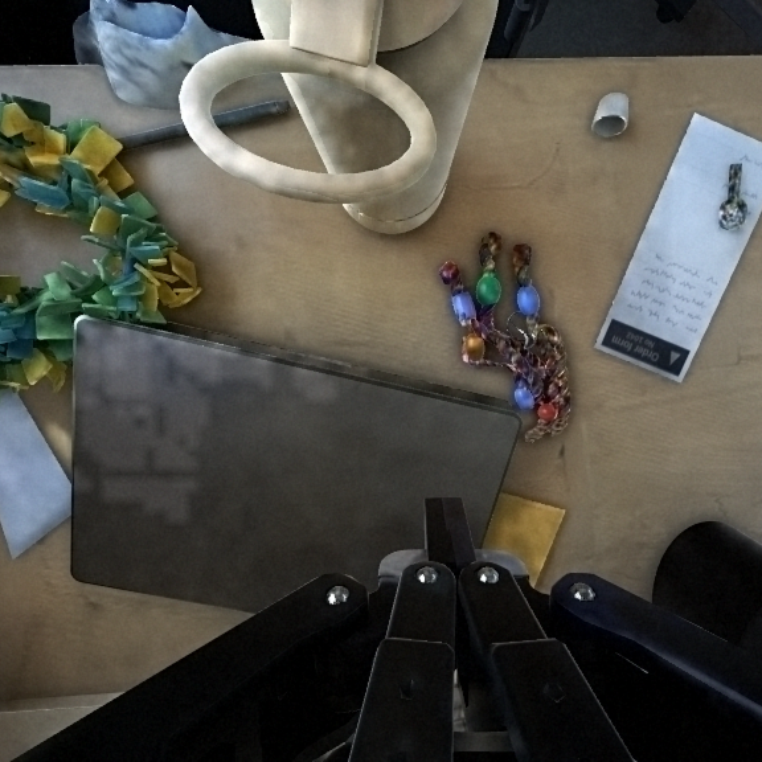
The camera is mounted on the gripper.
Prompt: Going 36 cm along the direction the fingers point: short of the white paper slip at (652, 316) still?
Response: no

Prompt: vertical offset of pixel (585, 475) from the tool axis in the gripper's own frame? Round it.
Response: 8 cm down

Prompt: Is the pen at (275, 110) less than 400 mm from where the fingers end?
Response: yes

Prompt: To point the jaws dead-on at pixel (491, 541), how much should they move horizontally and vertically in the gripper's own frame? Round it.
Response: 6 cm right and 14 cm down

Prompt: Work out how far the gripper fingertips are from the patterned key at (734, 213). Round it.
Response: approx. 39 cm

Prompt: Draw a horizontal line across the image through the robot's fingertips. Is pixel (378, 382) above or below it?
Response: above

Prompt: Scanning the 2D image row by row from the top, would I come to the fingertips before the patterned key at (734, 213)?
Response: no

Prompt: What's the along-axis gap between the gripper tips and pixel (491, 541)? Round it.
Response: approx. 22 cm

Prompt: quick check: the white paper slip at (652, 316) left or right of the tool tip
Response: right

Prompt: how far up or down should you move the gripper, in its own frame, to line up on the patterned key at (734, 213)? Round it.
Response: 16 cm up

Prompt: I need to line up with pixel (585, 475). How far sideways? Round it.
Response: 15 cm right

